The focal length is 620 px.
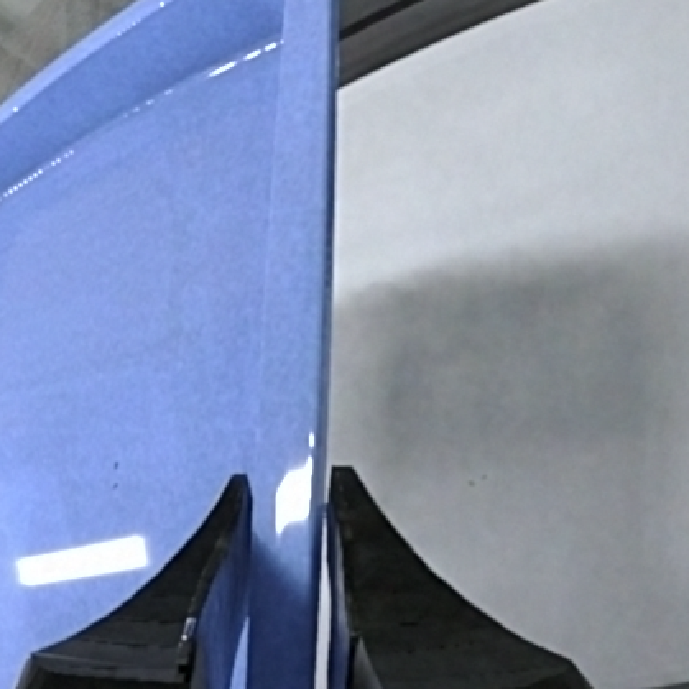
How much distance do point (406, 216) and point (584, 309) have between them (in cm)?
14.5

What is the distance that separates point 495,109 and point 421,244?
121mm

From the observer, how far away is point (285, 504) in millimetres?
98

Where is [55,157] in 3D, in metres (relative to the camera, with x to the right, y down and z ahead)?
(-0.117, -0.082, 0.232)

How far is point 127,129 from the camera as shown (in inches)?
8.21

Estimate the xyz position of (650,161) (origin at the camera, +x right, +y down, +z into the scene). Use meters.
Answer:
(0.192, -0.121, 0.350)

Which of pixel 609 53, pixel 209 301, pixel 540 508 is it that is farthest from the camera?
pixel 609 53

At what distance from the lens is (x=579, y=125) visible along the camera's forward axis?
384mm

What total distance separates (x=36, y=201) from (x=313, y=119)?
17.0cm

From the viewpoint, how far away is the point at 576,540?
29.5 cm

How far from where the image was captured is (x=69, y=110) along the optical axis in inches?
8.15

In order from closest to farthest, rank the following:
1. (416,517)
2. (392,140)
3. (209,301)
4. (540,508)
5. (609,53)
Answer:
(209,301)
(540,508)
(416,517)
(609,53)
(392,140)

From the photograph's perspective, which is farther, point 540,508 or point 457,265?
point 457,265

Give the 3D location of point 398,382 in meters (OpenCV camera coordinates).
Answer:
(0.034, 0.023, 0.383)

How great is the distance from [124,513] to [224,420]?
0.144 feet

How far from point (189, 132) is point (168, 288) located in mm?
55

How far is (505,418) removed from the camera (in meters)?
0.340

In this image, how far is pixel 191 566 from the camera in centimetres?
8.6

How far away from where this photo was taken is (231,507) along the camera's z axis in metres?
0.104

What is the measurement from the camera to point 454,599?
78mm

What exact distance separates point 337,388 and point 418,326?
0.219 ft
